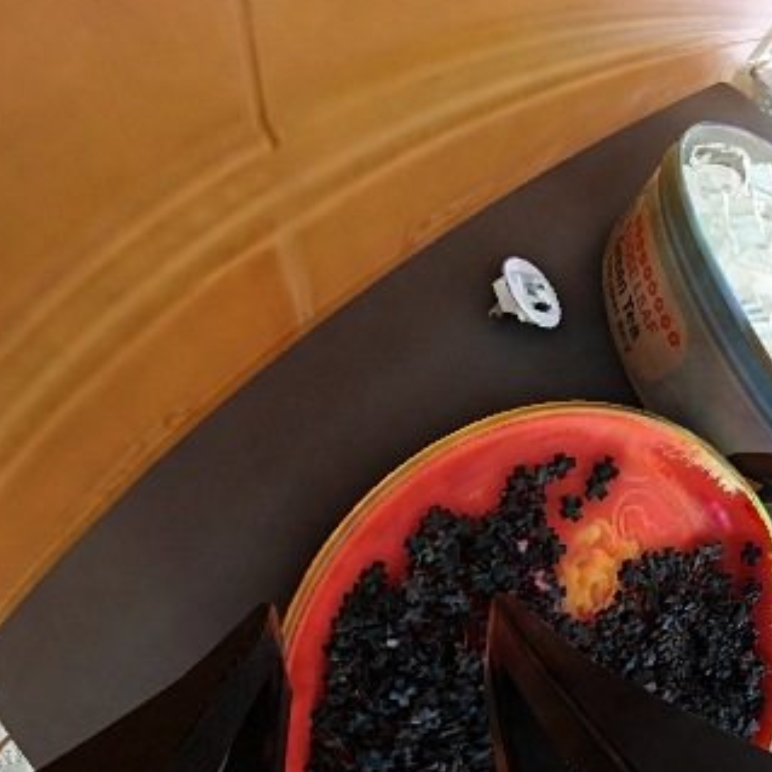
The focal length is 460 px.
<question>To aim at the round tin located at (690, 340), where should the TCP go, across and up or down? Give it in metres.</question>
<answer>0.116 m to the right and 0.052 m up in the gripper's frame.</answer>
<question>Along the approach axis only, how far from the fingertips to the round tin located at (690, 340)? Give it in metres.</question>
<answer>Around 0.070 m forward.</answer>
<question>is it lined up with point (482, 504) within 0.03 m or not
True or false?</question>
<answer>false</answer>
<question>how to center the jaws on point (124, 415)? left or right, up or down, how much
Give it in metres.</question>
<answer>0.086 m to the left and 0.027 m up to line up with point (124, 415).</answer>
<question>Sideways, where's the round red dish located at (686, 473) compared to the fingertips? Give it in metres.</question>
<answer>0.129 m to the right, approximately.</answer>
<question>Report the distance the round red dish lies ahead of the fingertips along the gripper's heading. Give it in metres.</question>
<answer>Roughly 0.069 m.</answer>
<question>From the fingertips, how far forward (along the gripper axis) is point (124, 415)? Give it in metres.</question>
<answer>Roughly 0.065 m ahead of the tips.</answer>
